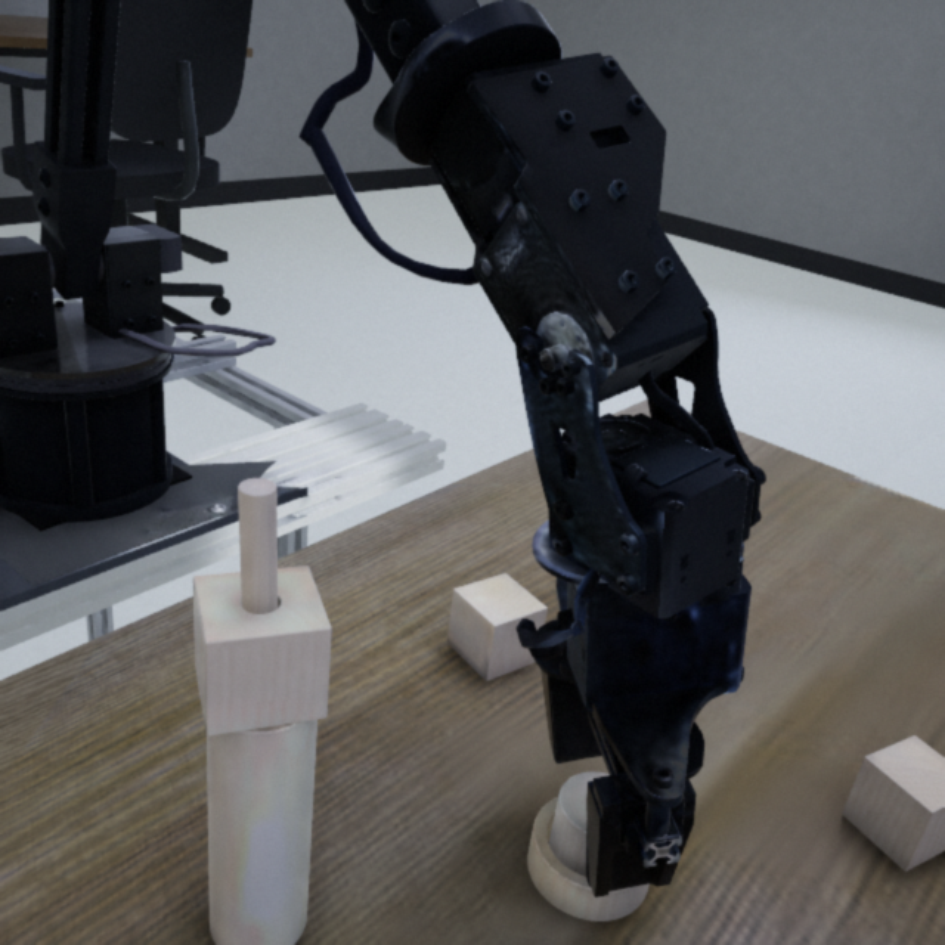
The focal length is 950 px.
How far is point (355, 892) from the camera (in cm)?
30.7
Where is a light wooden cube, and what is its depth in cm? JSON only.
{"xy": [914, 786], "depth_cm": 33.7}
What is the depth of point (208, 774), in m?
0.257
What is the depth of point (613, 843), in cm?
26.8
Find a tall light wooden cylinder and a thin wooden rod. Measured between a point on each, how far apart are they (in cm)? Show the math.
Tall light wooden cylinder: pixel (248, 897), depth ≈ 26.8 cm
Thin wooden rod: pixel (254, 564), depth ≈ 22.9 cm
Difference across the image ≈ 9.8 cm
Depth difference = 26.8 - 22.9 = 3.9 cm
Straight-line distance = sqrt(difference across the image^2 + depth difference^2) = sqrt(9.8^2 + 3.9^2) = 10.5 cm
